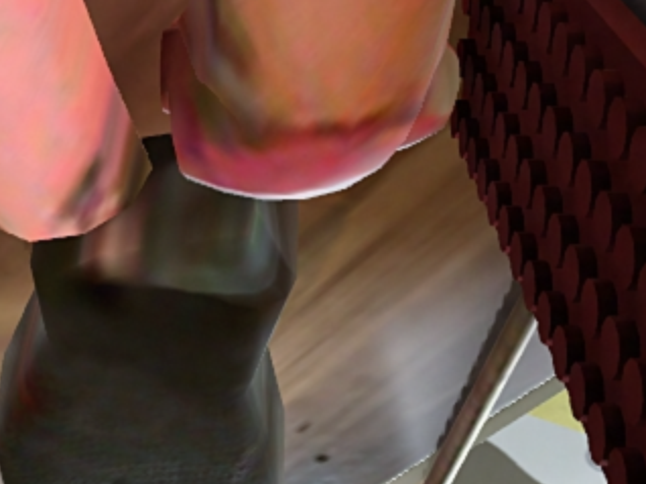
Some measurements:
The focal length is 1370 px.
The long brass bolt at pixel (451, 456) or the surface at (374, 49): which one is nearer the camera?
The surface at (374, 49)
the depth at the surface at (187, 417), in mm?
139 millimetres
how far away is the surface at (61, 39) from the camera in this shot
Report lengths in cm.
10.0 centimetres
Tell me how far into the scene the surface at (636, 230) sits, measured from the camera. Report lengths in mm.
66 millimetres
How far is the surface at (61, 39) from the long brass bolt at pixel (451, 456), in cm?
15.9 centimetres
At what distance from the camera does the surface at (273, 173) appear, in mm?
105 millimetres
